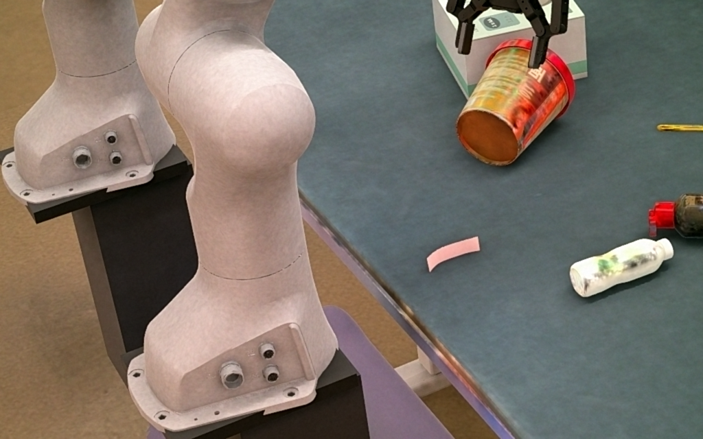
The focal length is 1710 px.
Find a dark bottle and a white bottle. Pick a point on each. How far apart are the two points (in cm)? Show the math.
Dark bottle: at (686, 224), depth ~ 188.9 cm
White bottle: at (635, 260), depth ~ 184.4 cm
Gap in the image plane ~ 7.5 cm
Depth gap = 188.9 - 184.4 = 4.5 cm
Distance = sqrt(gap in the image plane**2 + depth gap**2) = sqrt(7.5**2 + 4.5**2) = 8.7 cm
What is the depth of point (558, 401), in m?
1.717
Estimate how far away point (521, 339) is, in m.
1.805
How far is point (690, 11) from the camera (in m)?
2.351
